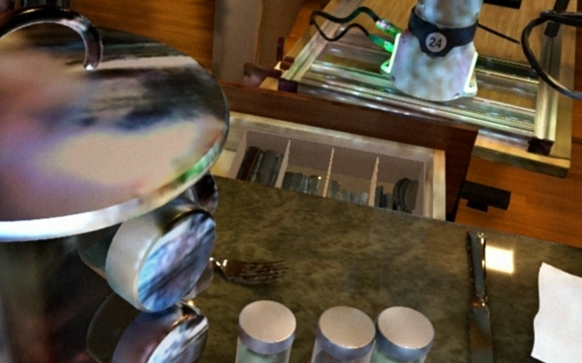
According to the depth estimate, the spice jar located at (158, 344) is 28 centimetres from the camera.
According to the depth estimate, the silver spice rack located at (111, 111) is 27 centimetres from the camera.
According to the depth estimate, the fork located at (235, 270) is 68 centimetres from the camera.
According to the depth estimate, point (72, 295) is 28 centimetres from the camera.
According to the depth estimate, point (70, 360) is 29 centimetres from the camera.
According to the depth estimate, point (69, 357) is 29 centimetres from the camera.
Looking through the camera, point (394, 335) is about 52 centimetres away.
